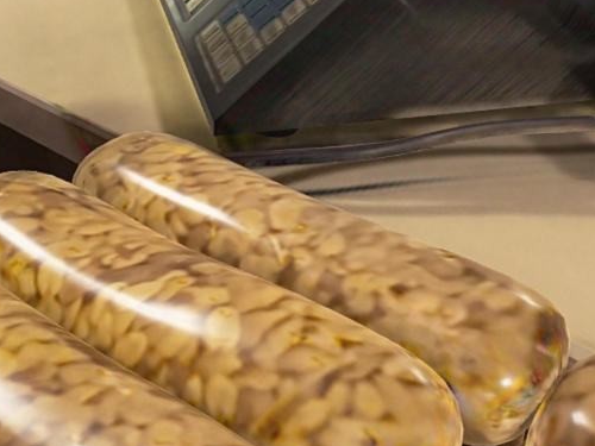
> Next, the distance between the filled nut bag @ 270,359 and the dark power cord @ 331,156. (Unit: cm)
14 centimeters.
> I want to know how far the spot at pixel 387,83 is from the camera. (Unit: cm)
33 centimeters.
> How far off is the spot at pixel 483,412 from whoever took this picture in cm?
19 centimeters.
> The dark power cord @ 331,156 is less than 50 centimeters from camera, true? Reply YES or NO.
YES.
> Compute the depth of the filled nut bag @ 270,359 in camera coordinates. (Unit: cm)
18 centimeters.
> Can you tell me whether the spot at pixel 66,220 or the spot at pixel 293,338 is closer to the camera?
The spot at pixel 293,338.
